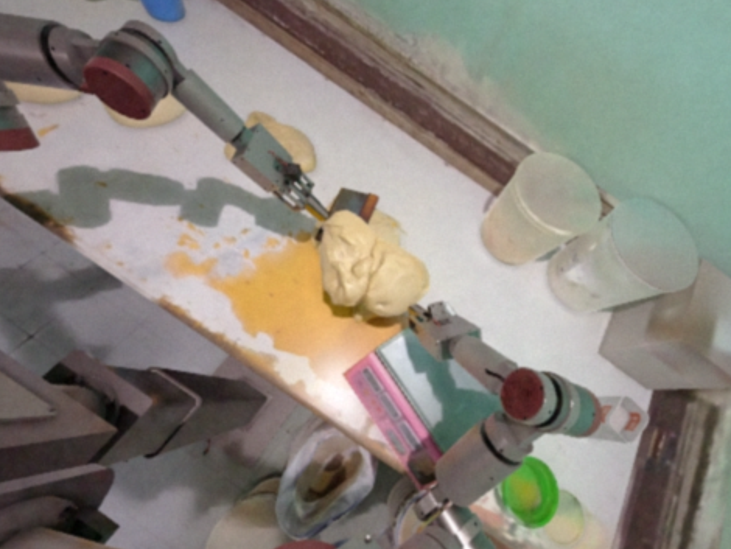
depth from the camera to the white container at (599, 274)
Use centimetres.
70.4

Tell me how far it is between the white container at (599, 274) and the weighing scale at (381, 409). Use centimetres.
68.1

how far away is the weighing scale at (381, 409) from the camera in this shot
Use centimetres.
65.7

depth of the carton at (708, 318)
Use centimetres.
61.6

